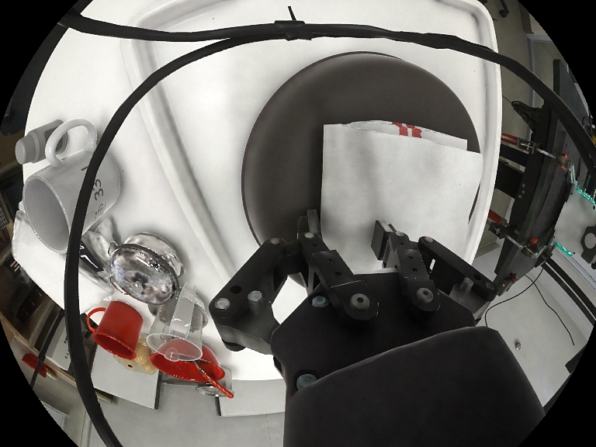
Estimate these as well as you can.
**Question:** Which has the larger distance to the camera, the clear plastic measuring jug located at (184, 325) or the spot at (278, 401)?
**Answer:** the spot at (278, 401)

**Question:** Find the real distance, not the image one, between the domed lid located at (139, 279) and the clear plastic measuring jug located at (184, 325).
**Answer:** 7.8 cm

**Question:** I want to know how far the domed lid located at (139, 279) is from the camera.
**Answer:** 20.2 cm

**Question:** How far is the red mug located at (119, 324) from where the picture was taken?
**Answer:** 24.5 cm

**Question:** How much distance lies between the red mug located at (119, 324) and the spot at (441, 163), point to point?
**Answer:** 47.8 cm

